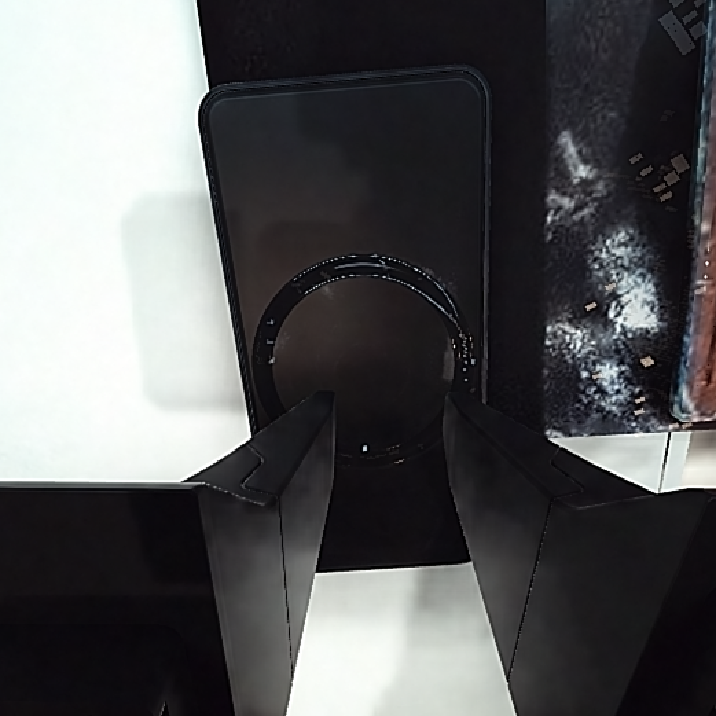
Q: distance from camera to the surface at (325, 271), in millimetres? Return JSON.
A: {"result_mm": 130}
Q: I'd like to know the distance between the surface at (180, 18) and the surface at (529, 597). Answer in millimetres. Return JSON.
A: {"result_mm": 156}
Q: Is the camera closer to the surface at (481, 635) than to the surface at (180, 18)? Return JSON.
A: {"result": false}
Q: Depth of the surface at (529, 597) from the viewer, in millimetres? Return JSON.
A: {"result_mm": 67}
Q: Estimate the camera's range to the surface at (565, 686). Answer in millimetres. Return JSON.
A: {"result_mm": 57}
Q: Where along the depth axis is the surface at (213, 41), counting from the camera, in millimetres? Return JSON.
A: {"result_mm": 133}
